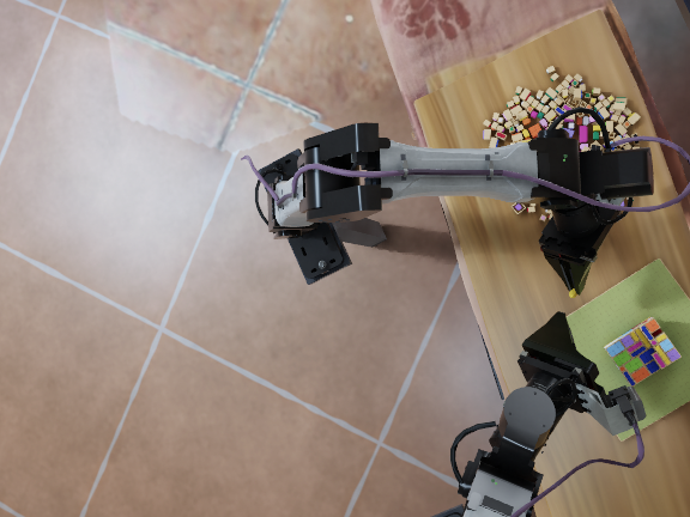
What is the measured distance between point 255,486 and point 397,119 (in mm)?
913

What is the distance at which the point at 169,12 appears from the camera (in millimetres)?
1817

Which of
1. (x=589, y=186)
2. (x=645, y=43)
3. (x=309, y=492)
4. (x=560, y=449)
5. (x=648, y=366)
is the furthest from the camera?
(x=309, y=492)

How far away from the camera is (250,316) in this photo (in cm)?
173.5

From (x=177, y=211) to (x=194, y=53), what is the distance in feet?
1.268

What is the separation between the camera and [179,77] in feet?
5.919

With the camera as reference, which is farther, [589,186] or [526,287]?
[526,287]

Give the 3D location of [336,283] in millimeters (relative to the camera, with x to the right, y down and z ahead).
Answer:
(-20, 56, 1678)

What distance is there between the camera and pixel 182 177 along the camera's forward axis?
5.885 feet

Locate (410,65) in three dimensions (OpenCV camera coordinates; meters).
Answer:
(0.106, -0.314, 1.181)

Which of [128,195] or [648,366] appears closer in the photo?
[648,366]

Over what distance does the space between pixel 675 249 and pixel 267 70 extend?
1056 millimetres

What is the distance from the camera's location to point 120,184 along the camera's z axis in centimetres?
184.0

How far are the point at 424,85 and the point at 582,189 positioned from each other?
41.9 cm

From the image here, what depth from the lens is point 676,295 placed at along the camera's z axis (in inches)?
40.70

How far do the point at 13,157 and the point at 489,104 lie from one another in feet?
4.405

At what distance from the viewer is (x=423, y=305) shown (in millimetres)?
1621

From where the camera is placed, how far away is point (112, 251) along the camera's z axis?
1.842m

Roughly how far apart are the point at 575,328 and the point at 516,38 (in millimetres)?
460

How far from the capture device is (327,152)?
78.3 centimetres

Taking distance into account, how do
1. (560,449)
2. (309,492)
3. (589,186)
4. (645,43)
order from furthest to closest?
(309,492) > (645,43) > (560,449) > (589,186)

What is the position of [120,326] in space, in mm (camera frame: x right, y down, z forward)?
(-553, 167, 1830)

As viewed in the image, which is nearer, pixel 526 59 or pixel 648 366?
pixel 648 366
